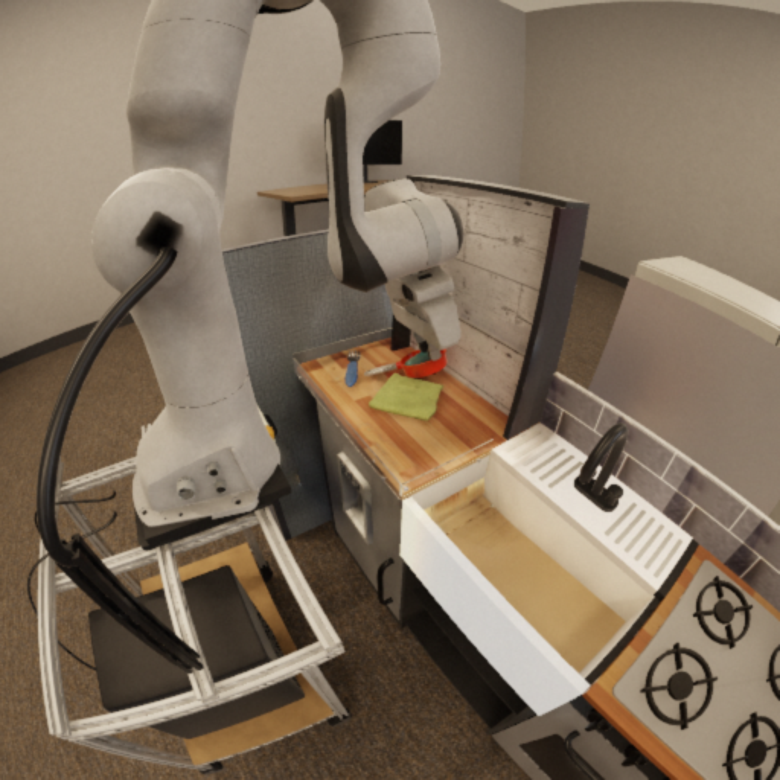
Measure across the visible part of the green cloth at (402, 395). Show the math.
Actual size ≈ 9.9 cm
Endpoints: (381, 389), (435, 404)
Size in the image = √((435 − 381)² + (404 − 389)²) = 56 px
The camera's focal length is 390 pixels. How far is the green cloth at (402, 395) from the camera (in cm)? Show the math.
Depth = focal length × actual size / size in the image = 390 × 9.9 / 56 = 68.9 cm
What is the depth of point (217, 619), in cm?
41.4
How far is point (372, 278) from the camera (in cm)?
45.6
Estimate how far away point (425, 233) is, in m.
0.447
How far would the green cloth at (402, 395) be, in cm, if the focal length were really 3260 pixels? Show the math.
Depth = focal length × actual size / size in the image = 3260 × 9.9 / 56 = 576.3 cm
